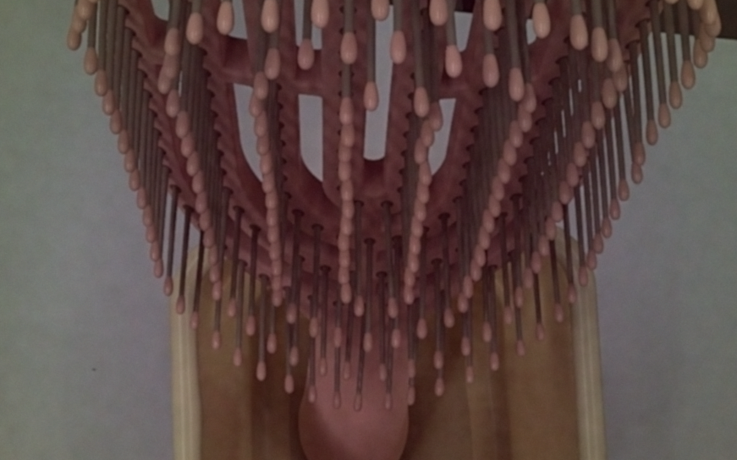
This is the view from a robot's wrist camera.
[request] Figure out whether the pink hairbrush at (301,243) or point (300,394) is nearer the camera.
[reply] the pink hairbrush at (301,243)
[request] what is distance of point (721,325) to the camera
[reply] ~303 millimeters
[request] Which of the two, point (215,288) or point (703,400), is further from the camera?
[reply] point (703,400)
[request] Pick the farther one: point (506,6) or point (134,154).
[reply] point (134,154)
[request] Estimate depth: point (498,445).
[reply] ~293 millimeters
